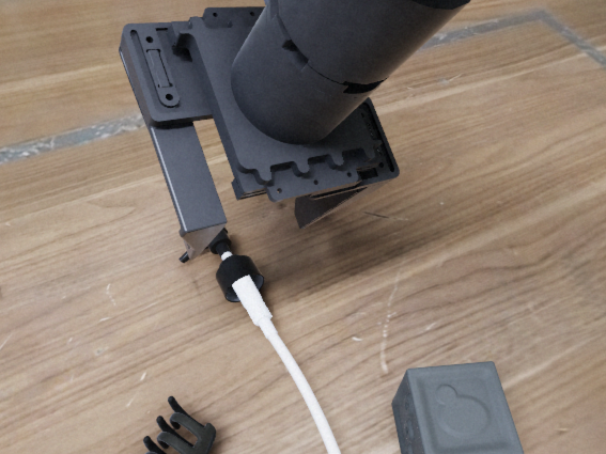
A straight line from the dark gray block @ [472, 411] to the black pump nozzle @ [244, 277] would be 0.17 m long.
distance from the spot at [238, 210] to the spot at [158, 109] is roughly 0.21 m
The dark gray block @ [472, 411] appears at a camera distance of 0.30 m.
